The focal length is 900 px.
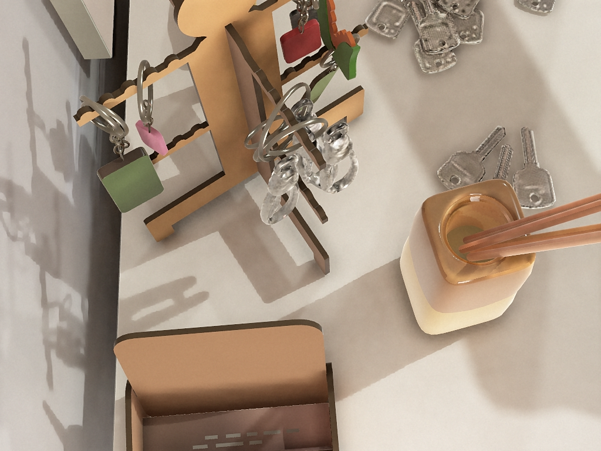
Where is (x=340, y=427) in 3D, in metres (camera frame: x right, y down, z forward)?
(0.020, 0.100, 0.449)

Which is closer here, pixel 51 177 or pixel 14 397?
pixel 14 397

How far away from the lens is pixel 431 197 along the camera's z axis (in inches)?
15.04

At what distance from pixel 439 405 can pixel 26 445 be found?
198 mm

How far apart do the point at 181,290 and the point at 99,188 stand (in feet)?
0.313

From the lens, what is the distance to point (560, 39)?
0.509 metres

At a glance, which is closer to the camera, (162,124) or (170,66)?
(170,66)

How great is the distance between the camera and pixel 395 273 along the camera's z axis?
18.57 inches

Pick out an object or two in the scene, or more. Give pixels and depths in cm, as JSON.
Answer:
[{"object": "silver keychains", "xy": [337, 135], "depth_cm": 35.3}, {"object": "key", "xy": [469, 164], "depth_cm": 48.6}, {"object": "red keychain", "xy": [306, 35], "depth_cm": 38.5}, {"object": "pink keychain", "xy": [147, 134], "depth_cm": 37.8}, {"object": "reed diffuser bottle", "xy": [437, 261], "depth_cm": 37.4}]

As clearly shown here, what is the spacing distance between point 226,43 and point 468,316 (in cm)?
17.6

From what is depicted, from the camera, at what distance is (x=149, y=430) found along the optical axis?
0.432 metres

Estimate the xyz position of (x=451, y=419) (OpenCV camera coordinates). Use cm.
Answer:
(7.5, 9.6, 44.8)

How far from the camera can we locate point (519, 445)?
1.453 ft

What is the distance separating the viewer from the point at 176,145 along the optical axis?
0.398m

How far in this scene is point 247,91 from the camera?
0.371 metres

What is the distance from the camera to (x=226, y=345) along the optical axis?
15.30 inches

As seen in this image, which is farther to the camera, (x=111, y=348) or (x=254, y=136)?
(x=111, y=348)

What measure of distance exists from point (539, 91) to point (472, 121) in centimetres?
4.1
